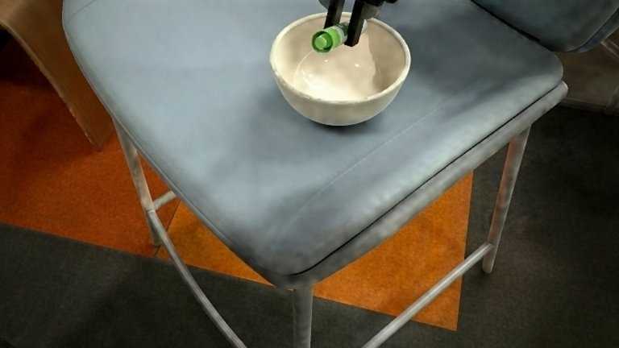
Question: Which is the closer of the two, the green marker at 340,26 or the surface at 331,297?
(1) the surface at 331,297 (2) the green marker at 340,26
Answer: 2

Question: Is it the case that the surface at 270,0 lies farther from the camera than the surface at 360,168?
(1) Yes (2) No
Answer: 1

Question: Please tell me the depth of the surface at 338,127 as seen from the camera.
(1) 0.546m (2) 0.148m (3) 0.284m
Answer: 1

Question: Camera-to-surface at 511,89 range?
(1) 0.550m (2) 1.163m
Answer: 1

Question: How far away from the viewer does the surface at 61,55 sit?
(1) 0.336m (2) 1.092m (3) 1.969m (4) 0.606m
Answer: 2

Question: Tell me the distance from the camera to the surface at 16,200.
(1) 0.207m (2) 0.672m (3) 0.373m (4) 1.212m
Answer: 4

